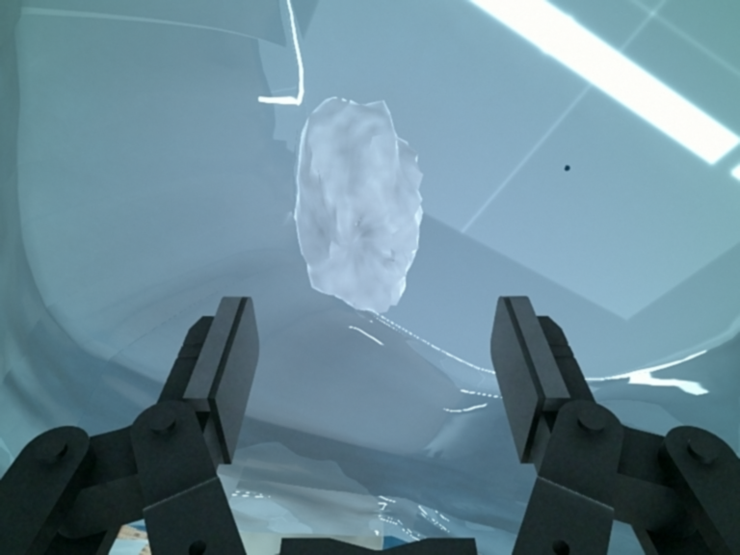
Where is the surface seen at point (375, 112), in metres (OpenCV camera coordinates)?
(0.002, -0.055, 0.175)

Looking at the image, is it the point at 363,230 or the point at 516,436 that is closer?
the point at 516,436

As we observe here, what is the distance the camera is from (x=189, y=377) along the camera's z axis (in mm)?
117

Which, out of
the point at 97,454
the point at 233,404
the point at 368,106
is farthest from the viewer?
the point at 368,106

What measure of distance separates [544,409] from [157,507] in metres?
0.075

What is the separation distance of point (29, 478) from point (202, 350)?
0.039 meters

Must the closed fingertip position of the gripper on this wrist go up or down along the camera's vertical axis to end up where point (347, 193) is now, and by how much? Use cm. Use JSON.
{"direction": "up", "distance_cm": 4.2}

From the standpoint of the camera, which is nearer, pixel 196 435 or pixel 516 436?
pixel 196 435

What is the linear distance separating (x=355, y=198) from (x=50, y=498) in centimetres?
12.4

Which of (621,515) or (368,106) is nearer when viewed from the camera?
(621,515)

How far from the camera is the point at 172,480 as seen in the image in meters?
0.090

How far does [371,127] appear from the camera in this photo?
17.4 cm

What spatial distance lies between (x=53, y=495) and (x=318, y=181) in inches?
4.83

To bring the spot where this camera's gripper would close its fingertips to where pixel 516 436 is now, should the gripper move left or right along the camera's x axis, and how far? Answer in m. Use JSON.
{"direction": "right", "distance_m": 0.033}

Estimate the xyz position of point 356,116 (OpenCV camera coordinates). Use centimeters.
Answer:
(-0.4, -5.4, 17.4)

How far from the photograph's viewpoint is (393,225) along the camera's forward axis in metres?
0.189

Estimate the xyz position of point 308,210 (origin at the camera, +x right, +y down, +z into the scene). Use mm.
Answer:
(-23, -25, 199)

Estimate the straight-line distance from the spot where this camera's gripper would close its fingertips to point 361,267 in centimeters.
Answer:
6.6

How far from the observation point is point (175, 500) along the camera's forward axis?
82 mm

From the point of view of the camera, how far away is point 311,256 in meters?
0.207

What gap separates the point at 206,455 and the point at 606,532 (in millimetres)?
67

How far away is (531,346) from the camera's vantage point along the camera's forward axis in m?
0.119

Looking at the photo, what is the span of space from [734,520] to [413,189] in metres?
0.138

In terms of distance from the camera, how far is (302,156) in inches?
7.34

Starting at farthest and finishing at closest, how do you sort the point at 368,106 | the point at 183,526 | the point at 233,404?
the point at 368,106 → the point at 233,404 → the point at 183,526

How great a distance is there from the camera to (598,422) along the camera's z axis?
9.9 centimetres

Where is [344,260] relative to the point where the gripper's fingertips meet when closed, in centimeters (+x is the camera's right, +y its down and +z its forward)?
(-1.1, -1.9, 6.1)
